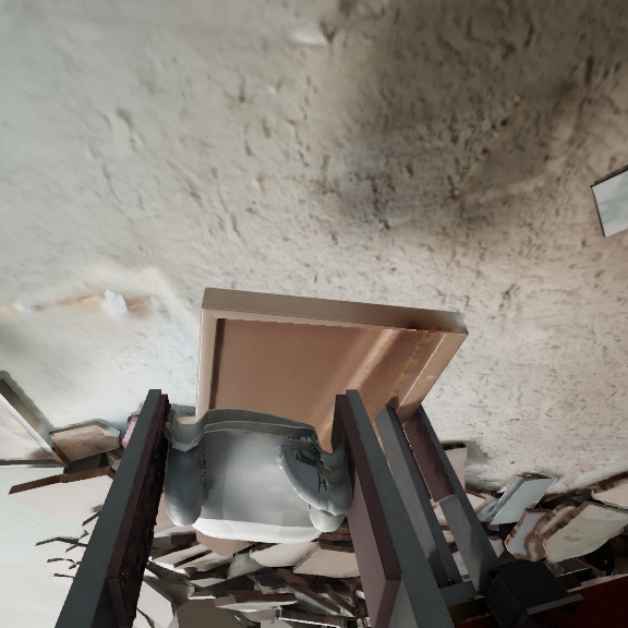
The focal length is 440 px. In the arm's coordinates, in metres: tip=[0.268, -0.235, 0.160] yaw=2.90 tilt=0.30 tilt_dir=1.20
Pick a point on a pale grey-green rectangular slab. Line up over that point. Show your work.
Pale grey-green rectangular slab: at (625, 196)
Where the gripper would land: (265, 137)
Offset right in the picture ≈ 0.240 m
Offset up in the picture ≈ -0.033 m
Picture right, in the arm's axes = (cos(yaw), sin(yaw)) = (cos(2.90), sin(2.90)) = (-0.971, 0.239)
Picture up, in the arm's axes = (-sin(yaw), cos(yaw)) = (-0.239, -0.971)
Move = offset right × picture right + offset up × picture up = 0.240 × (-0.971, 0.239) + (-0.033) × (-0.239, -0.971) = (-0.225, 0.089) m
New position = tip + move = (0.268, -0.235) + (-0.225, 0.089) = (0.043, -0.146) m
Length of the move = √((-0.225)² + 0.089²) = 0.242 m
Lined up before the move (within 0.02 m)? 0.242 ≥ 0.02, so no
